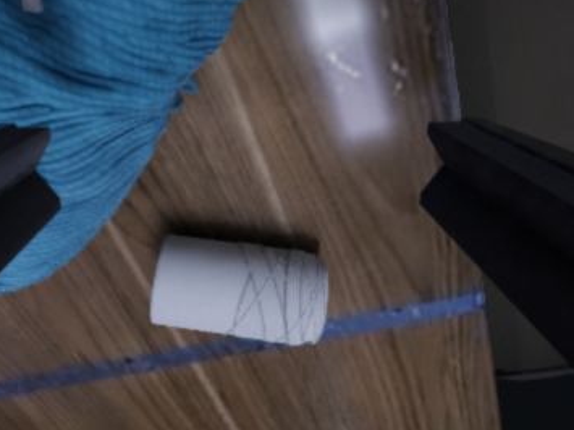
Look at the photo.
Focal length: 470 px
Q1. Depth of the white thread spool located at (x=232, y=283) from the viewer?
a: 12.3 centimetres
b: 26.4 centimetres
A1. b

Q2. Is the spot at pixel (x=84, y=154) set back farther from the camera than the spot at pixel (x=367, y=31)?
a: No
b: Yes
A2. a

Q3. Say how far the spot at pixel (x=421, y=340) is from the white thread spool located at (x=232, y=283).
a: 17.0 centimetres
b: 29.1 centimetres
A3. a

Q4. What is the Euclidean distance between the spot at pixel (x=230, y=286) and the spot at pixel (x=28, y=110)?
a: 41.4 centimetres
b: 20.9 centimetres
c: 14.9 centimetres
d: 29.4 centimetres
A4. c

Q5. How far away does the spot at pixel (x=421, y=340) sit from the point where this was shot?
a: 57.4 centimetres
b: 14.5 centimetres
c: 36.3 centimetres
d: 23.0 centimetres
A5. c

